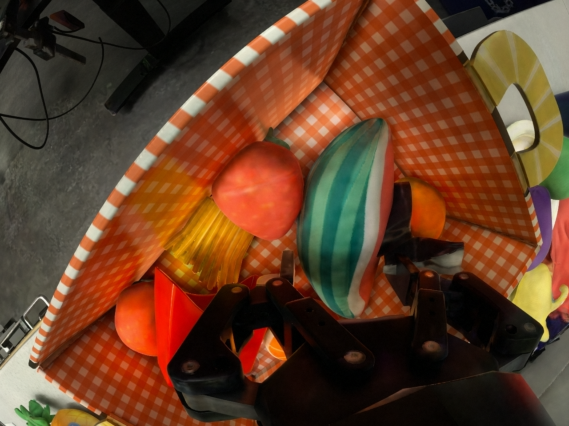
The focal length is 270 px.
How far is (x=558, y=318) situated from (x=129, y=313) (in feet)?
1.85

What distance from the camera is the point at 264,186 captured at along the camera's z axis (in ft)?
0.39

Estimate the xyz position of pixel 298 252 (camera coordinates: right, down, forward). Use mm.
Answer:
(9, 25, 163)

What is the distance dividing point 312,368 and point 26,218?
1.60 metres

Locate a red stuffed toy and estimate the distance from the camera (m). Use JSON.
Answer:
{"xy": [248, 182], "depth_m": 0.119}

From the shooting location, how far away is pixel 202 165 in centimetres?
10.9

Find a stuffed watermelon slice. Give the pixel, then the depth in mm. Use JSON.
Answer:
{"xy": [353, 158], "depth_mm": 119}

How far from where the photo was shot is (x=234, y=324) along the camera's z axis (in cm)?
11.4

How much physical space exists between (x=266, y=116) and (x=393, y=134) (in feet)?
0.26

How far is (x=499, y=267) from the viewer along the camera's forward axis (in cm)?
12.3

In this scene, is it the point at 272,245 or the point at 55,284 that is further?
the point at 55,284

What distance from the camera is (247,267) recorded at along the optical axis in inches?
7.15

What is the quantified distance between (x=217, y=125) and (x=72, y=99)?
127.0cm

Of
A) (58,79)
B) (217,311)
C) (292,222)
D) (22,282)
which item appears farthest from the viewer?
(22,282)

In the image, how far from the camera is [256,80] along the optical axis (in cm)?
8.2

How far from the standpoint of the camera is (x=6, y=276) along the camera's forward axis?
966 mm

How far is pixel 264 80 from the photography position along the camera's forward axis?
0.09 metres

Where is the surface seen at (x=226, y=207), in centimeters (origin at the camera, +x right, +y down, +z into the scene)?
(-2.8, -0.3, 12.8)

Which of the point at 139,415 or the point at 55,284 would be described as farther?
the point at 55,284
